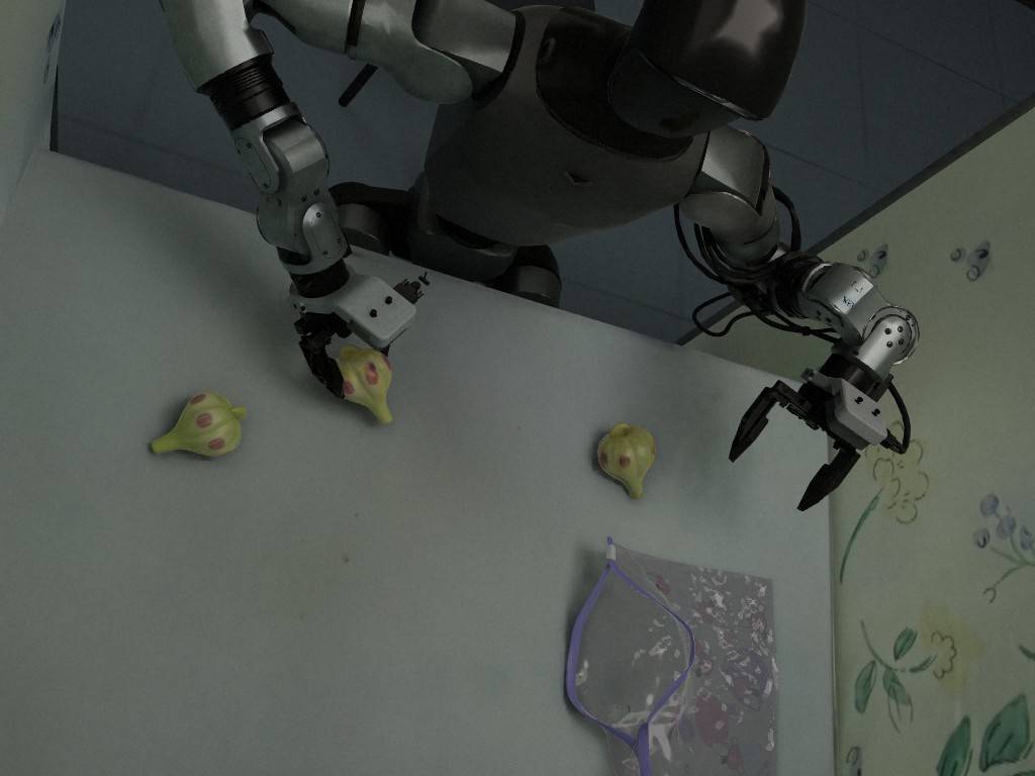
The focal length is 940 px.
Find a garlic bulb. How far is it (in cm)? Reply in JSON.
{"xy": [373, 381], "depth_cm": 89.2}
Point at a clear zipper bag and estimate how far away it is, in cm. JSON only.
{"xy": [719, 634], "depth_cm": 104.0}
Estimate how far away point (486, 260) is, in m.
1.109
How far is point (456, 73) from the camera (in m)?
0.741
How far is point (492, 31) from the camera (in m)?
0.746
